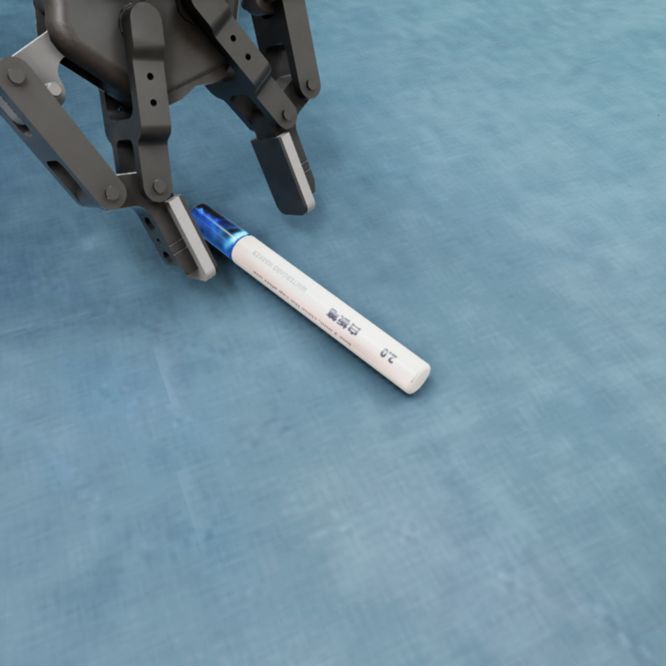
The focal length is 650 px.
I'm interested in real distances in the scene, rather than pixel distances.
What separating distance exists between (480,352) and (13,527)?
0.195 metres

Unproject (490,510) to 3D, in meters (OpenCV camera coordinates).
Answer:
(0.058, 0.065, 0.239)

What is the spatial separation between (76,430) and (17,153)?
18.9cm

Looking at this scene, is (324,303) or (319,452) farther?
(324,303)

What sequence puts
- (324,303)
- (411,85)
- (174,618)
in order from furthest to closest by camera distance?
(411,85) → (324,303) → (174,618)

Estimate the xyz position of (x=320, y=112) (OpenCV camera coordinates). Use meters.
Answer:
(-0.008, -0.133, 0.392)

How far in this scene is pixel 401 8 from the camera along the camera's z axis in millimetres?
477

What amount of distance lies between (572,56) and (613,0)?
0.321 feet

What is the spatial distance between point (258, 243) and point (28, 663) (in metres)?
0.184

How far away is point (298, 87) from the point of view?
28.5 centimetres

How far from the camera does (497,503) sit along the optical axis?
0.789 feet

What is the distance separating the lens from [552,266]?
12.49 inches

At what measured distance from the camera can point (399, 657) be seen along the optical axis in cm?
20.7

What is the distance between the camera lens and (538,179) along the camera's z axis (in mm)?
358

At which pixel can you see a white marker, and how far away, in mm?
(268, 265), 292 mm

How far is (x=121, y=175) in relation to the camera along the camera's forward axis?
9.66 inches

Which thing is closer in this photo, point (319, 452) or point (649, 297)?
point (319, 452)

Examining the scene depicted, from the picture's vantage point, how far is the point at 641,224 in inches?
13.31
